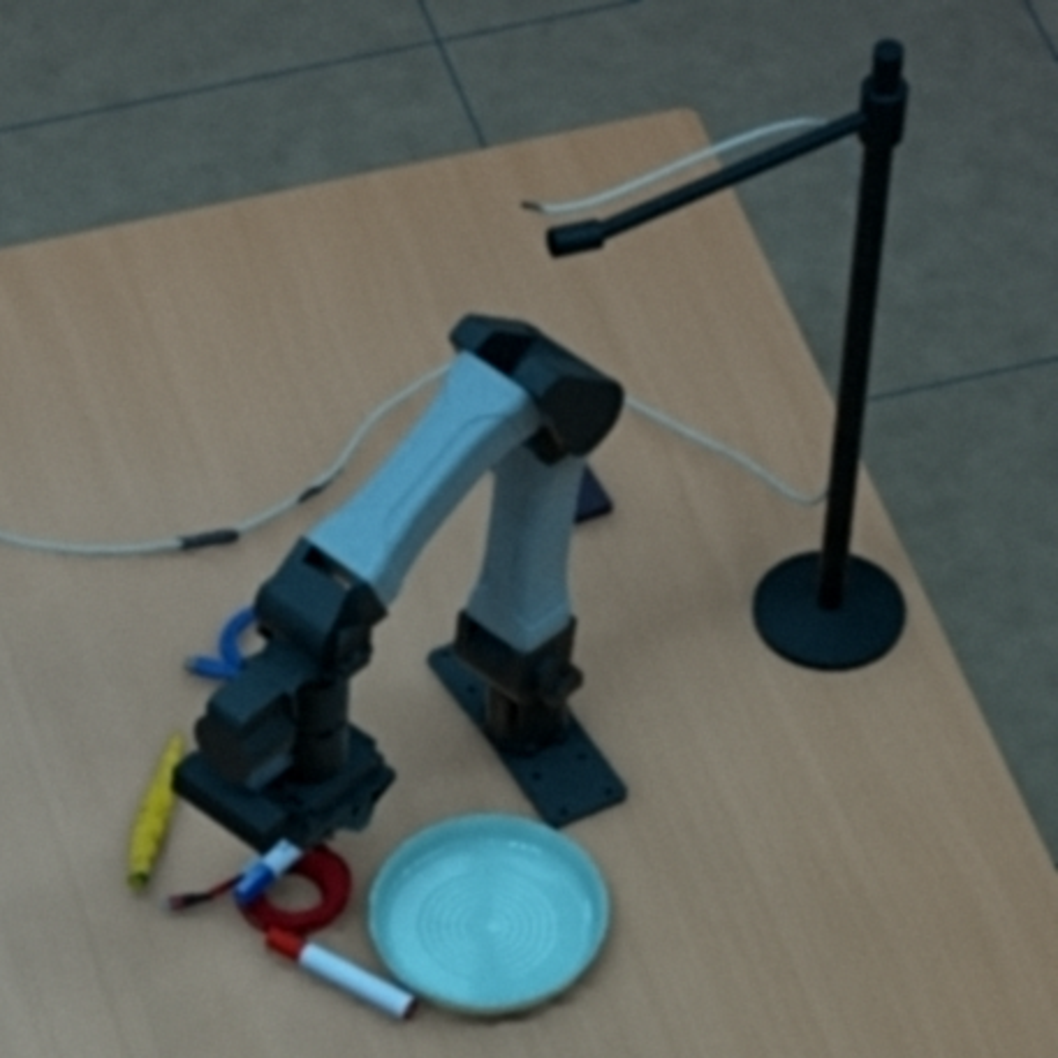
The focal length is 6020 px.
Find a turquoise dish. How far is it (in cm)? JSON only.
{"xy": [450, 948], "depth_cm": 450.7}
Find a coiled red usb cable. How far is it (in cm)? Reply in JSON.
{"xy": [318, 869], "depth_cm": 455.3}
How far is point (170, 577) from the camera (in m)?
4.751
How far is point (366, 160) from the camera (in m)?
6.087
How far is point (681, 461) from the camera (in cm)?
482.0
